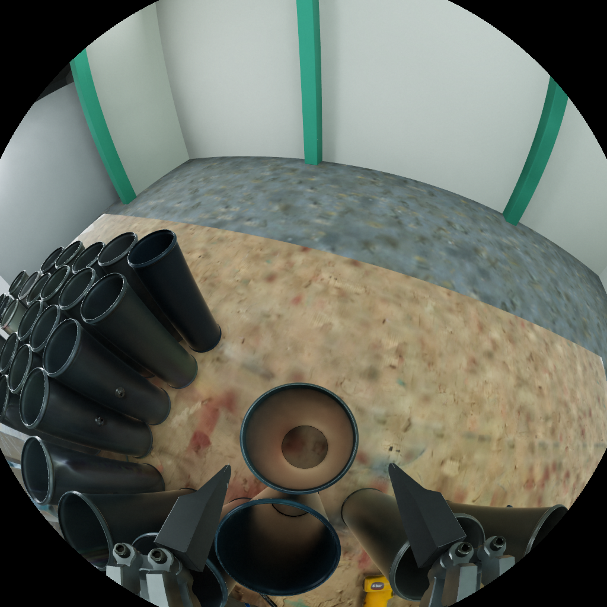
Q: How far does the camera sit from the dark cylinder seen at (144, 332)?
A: 28.8 centimeters
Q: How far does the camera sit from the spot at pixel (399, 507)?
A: 7.1 centimeters
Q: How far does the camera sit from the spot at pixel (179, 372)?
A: 39.0 centimeters
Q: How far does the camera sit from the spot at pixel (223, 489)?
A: 7.9 centimeters
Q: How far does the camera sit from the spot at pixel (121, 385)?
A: 26.2 centimeters
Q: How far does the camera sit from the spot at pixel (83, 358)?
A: 19.2 centimeters
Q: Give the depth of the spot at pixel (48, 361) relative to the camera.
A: 17.2 centimeters
